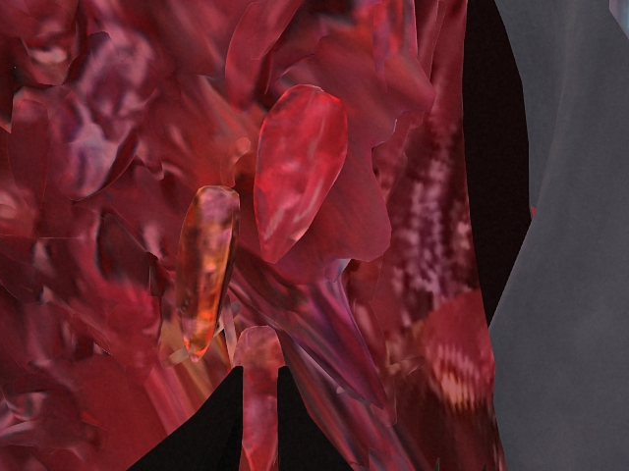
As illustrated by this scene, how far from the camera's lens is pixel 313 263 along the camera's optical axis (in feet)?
0.47

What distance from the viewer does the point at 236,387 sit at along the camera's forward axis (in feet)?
0.36

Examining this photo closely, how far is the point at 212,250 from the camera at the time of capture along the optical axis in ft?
0.46

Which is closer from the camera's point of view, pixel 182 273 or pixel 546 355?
pixel 182 273

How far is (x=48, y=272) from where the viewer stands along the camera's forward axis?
0.614 feet

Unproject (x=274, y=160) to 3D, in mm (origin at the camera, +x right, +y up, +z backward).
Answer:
(-13, 24, -119)

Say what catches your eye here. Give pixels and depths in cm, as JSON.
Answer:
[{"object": "mottled orange chili", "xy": [202, 260], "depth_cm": 14.2}]

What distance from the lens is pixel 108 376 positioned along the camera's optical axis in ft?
0.70

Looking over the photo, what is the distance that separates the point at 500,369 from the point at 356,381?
0.299 ft

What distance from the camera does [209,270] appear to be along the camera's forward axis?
0.477ft

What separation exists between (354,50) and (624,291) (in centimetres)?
13.7

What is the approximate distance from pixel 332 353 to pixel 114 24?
15.1cm

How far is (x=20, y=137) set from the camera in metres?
0.14

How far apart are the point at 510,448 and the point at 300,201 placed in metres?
0.16

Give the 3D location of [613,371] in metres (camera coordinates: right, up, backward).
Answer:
(0.115, -0.053, -0.155)

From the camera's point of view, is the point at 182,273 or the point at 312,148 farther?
the point at 182,273

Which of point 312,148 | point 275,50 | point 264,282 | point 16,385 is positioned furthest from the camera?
point 16,385

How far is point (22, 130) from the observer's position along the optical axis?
141mm
